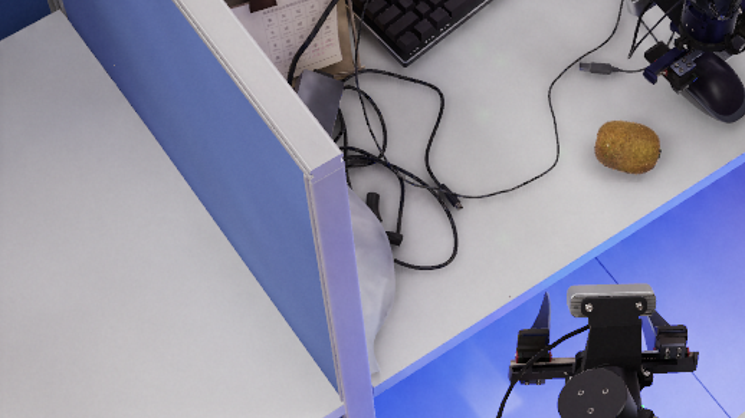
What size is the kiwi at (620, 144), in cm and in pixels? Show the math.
Actual span ≈ 7.0 cm
Opposite edges: (597, 139), (659, 154)
Span in pixels = √((659 - 597)² + (154 - 139)²) = 64 px
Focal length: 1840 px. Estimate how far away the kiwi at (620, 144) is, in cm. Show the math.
Distance from the camera = focal length × actual span / span in pixels = 1840 × 7.0 / 64 = 201.2 cm
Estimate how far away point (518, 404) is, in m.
2.692
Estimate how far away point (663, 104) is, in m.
2.057
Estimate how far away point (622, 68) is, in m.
2.079
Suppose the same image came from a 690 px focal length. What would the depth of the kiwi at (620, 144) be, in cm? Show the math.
Distance from the camera = focal length × actual span / span in pixels = 690 × 7.0 / 64 = 75.5 cm
